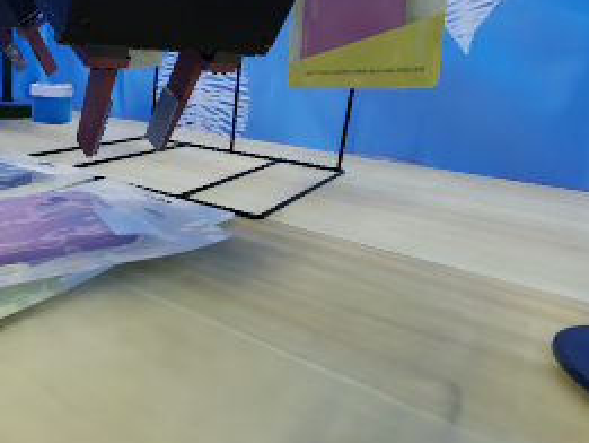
Q: Any idea how far the point at <497, 46> is from the point at <475, 166>, in centimetres? Just the number.
A: 12.6
Q: Which is closer to where the photo was taken from, the point at <213, 96> or the point at <497, 46>?
A: point at <497, 46>
Q: Please compute the straight-line distance between the point at <118, 57> and the point at <217, 28>. Answer in centimetres. Just the number.
A: 6.0
Q: What's the range from the camera to the point at <217, 28>, in centimetres? Just the number.
A: 25.8
Q: What distance is there between the point at <163, 136> and the point at <213, 96>, in centimetres? Just the number.
A: 40.4
Q: What's the camera depth reading for the point at <475, 166>, in centimetres? Just the number.
A: 60.9
